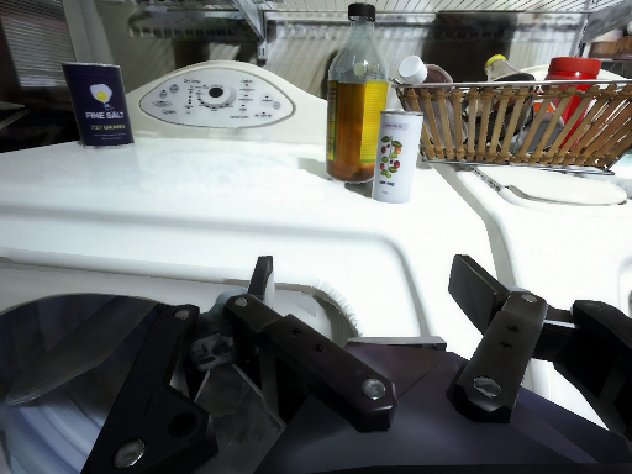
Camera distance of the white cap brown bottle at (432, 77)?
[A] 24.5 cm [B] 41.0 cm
B
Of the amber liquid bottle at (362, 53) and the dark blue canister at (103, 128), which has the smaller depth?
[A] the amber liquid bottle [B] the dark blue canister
A
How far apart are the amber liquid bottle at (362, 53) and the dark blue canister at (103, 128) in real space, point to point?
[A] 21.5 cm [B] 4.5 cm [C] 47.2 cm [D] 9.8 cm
C
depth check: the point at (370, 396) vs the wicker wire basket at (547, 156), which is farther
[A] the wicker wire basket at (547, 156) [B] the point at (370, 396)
A
